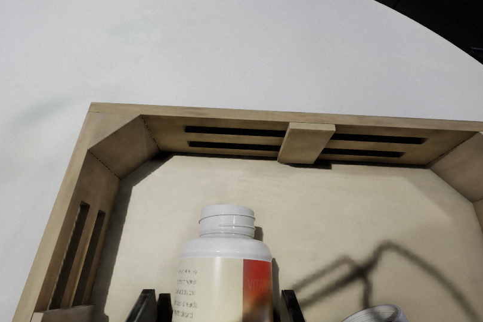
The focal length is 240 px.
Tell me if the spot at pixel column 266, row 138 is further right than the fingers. Yes
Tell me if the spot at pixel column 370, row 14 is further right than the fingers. Yes
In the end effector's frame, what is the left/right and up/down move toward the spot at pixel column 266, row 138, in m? 0.034 metres to the right, 0.097 metres up
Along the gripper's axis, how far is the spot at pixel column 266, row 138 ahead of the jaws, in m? 0.046 metres
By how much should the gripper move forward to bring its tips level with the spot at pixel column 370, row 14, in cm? 18.8 centimetres
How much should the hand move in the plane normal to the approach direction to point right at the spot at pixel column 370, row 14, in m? 0.171 metres to the right, 0.233 metres up
